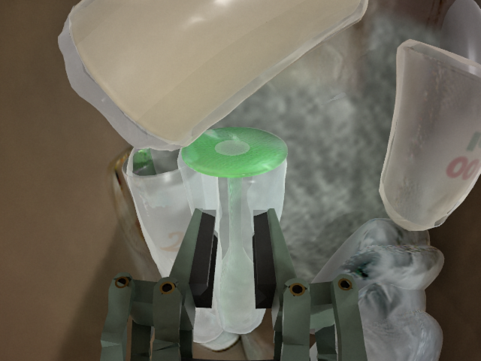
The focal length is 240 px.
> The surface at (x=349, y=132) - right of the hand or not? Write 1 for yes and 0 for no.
1
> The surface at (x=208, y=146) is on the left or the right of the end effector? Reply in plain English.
My answer: left.
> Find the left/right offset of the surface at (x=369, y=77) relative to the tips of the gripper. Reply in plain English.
Something like 3.6 inches to the right.
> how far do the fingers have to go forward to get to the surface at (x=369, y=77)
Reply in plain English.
2.0 inches more.
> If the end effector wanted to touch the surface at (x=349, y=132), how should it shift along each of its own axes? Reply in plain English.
Shift 3.3 inches to the right, 1.5 inches up and 2.1 inches forward.
